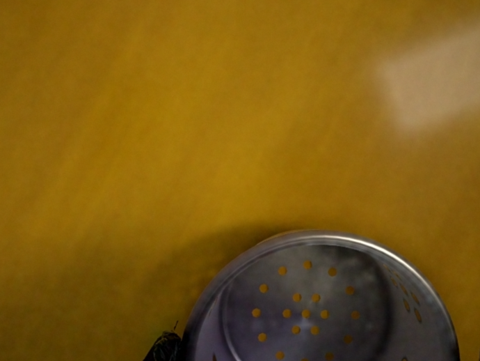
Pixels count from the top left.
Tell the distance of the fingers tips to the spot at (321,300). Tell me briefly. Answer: My estimate: 34 mm.
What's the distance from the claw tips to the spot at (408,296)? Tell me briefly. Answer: 31 mm, roughly.
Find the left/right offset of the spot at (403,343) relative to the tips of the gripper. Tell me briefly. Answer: Just about 27 mm to the right.
